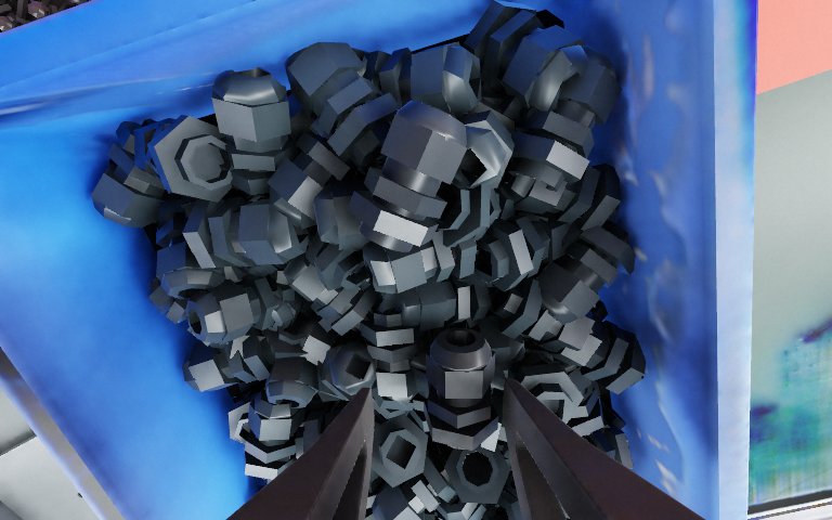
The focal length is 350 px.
The approach depth from the fingertips to the point at (623, 200) is about 2.1 centimeters.
The end effector points straight at the point at (414, 311) after shifting 0.7 centimeters to the left and 2.3 centimeters up.
The left/right displacement of the point at (195, 250) relative to the tool tip is 7.1 centimeters to the left.
Counting only the direction the gripper points, the point at (195, 250) is ahead of the jaw tips by 1.1 centimeters.
Depth aside, aligning with the point at (623, 200) needs a move of 5.5 centimeters to the right and 5.8 centimeters up.
Depth-wise, along the approach, the point at (414, 311) lies in front of the fingers by 1.4 centimeters.
In the end effector frame, the vertical misalignment between the approach axis and the point at (195, 250) is 4.5 centimeters up.
